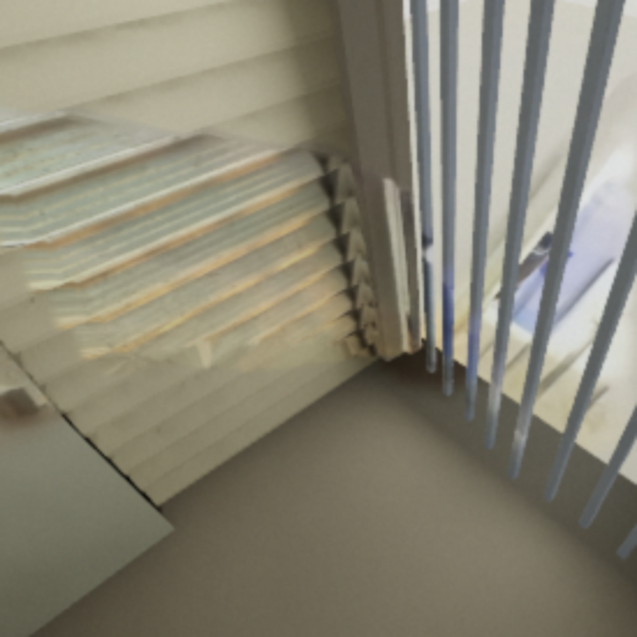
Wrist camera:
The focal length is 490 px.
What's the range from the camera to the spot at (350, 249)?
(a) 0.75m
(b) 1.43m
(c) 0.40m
b
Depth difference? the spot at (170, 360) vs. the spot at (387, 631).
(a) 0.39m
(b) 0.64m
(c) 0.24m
c
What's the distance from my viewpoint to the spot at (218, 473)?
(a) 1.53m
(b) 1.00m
a
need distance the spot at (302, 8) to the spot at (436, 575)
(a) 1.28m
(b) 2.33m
a
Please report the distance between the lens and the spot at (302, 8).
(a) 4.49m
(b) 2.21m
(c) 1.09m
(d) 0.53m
c
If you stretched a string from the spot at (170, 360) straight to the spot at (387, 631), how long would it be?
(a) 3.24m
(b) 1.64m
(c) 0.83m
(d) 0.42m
c
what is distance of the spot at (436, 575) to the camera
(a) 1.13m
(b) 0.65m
a
